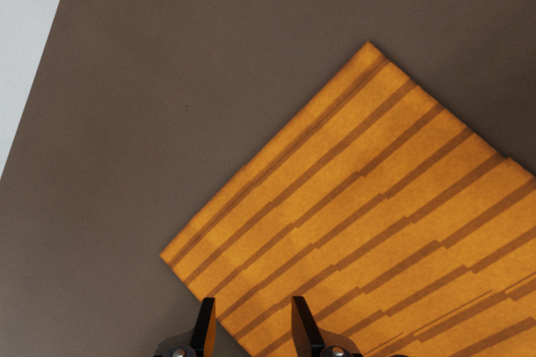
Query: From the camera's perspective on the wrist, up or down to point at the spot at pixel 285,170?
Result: Up.
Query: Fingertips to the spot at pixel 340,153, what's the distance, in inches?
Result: 5.4 inches.
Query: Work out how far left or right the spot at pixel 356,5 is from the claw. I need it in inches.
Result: 3.2 inches to the right.
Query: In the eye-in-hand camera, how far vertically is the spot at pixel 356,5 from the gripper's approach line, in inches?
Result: 7.9 inches up.
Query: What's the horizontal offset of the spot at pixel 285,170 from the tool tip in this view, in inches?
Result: 1.3 inches to the right.
